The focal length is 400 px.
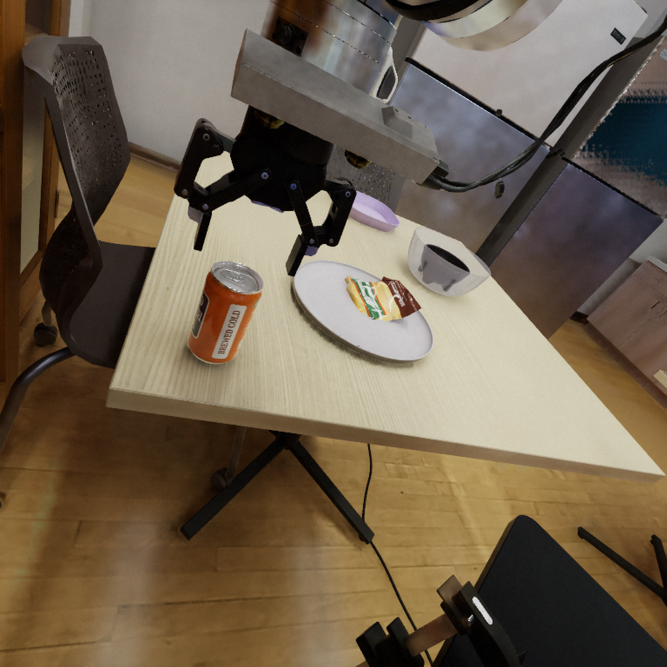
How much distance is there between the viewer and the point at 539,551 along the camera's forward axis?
0.407 metres

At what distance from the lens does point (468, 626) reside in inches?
10.62

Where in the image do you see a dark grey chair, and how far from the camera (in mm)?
(73,273), 637 mm

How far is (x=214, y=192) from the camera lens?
0.329m

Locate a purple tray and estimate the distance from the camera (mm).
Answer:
(376,214), 1178 mm

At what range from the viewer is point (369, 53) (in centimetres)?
26.5

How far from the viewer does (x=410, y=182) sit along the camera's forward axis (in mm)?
1838

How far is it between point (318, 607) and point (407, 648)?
2.555 ft

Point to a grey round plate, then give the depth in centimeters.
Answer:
(374, 340), 62.5 centimeters

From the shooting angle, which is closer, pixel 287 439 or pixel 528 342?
pixel 528 342

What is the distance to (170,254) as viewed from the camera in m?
0.567

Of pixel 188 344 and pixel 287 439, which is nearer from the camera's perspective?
pixel 188 344

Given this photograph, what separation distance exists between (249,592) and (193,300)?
774 millimetres

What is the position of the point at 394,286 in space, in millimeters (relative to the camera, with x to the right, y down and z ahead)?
(112, -87, 725)

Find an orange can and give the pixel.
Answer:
(209,333)

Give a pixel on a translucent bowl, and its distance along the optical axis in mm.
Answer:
[418, 260], 865 mm

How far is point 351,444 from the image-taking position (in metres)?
1.423

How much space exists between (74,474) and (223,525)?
37.9cm

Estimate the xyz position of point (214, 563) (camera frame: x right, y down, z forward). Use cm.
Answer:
(-28.4, 54.7, 94.3)

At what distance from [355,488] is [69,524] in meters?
0.778

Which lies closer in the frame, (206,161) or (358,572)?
(206,161)

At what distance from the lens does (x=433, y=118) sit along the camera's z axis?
1677 mm
